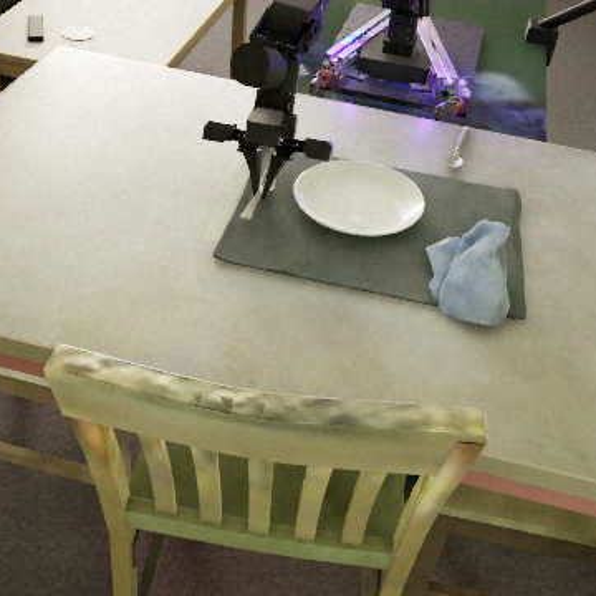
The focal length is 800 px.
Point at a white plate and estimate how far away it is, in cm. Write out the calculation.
Pixel: (350, 191)
Edge pixels: (295, 197), (423, 197)
Span in the image = 423 - 295 = 128 px
Actual span ≈ 19.7 cm
Depth = focal length * actual span / span in the image = 800 * 19.7 / 128 = 123.1 cm
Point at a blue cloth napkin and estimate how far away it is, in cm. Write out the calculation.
Pixel: (467, 283)
Edge pixels: (434, 272), (506, 272)
Span in the image = 506 - 434 = 72 px
Actual span ≈ 9.6 cm
Depth = focal length * actual span / span in the image = 800 * 9.6 / 72 = 106.7 cm
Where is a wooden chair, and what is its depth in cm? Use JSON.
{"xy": [317, 480], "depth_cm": 86.5}
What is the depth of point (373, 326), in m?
1.02
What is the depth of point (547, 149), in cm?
142.2
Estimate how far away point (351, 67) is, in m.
1.59
